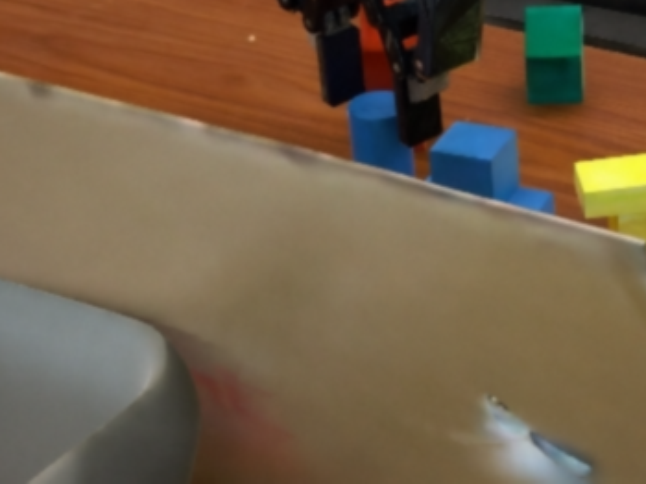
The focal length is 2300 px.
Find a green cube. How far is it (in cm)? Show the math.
Pixel: (547, 84)
Edges: (526, 73), (582, 70)
Span in pixels = sqrt((582 - 526)^2 + (73 - 70)^2) = 56 px
Physical span: about 3.0 cm
Distance from the camera = focal length * physical span / span in pixels = 2300 * 3.0 / 56 = 123.2 cm
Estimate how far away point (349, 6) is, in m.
1.100
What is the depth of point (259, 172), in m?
0.871
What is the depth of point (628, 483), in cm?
87.4
